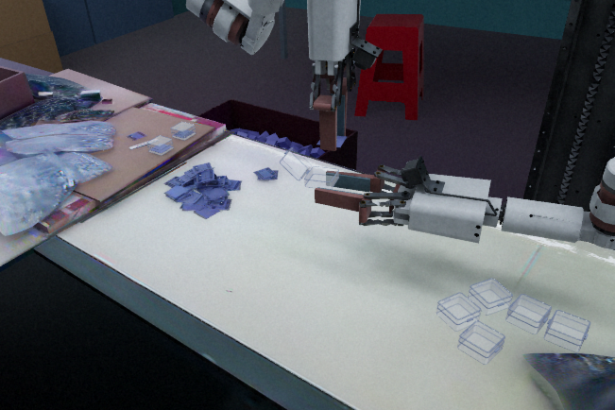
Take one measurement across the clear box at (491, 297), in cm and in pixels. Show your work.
True span: about 4.4 cm
Edges: (477, 282), (503, 309)
Span in pixels = sqrt((503 - 477)^2 + (309 - 282)^2) = 37 px
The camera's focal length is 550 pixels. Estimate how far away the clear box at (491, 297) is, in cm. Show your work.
Depth = focal length * true span / span in pixels = 550 * 4.4 / 37 = 65.4 cm
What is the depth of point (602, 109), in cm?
99.8
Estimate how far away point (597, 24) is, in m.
0.938
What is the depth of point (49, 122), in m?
1.218
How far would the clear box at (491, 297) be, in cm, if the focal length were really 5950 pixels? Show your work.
Depth = focal length * true span / span in pixels = 5950 * 4.4 / 37 = 707.6 cm
